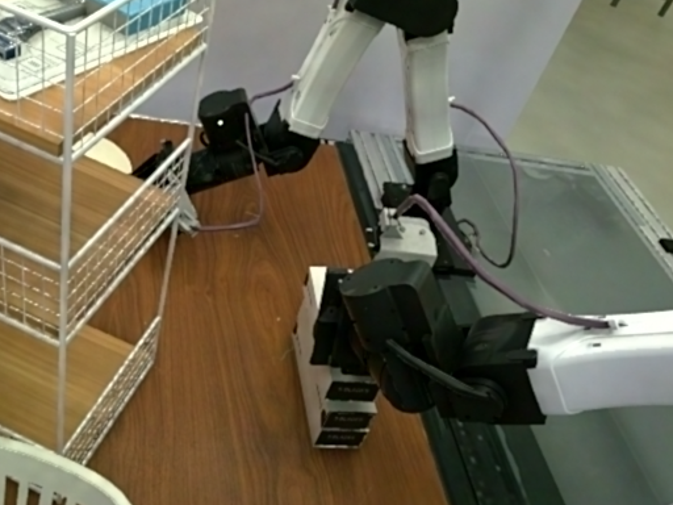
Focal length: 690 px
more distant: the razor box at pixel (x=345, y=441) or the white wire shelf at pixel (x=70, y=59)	The razor box
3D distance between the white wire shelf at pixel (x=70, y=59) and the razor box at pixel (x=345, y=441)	0.559m
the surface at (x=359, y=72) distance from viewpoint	1.241m
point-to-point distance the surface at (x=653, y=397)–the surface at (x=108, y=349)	0.543m
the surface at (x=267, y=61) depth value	1.189m
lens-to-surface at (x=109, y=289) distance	0.527m
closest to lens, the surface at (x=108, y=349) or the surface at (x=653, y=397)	The surface at (x=653, y=397)
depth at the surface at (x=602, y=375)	0.490m
